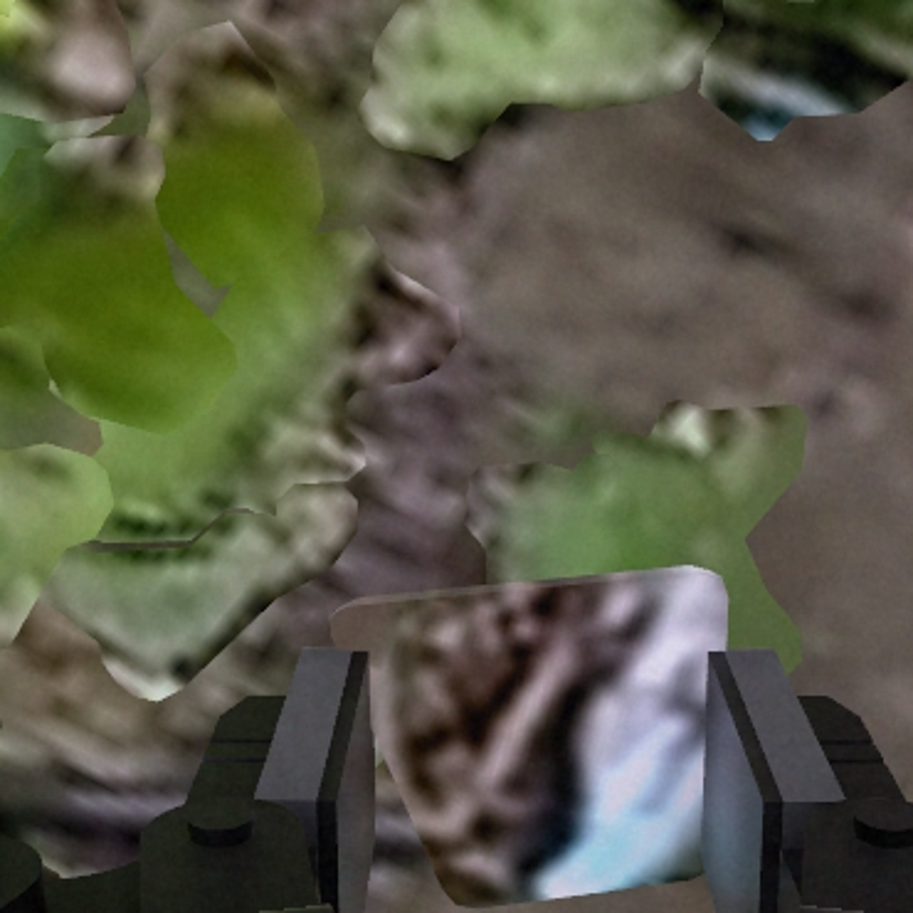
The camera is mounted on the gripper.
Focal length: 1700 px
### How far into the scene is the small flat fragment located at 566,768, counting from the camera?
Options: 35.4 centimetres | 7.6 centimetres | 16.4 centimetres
16.4 centimetres

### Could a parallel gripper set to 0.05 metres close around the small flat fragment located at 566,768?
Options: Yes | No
Yes

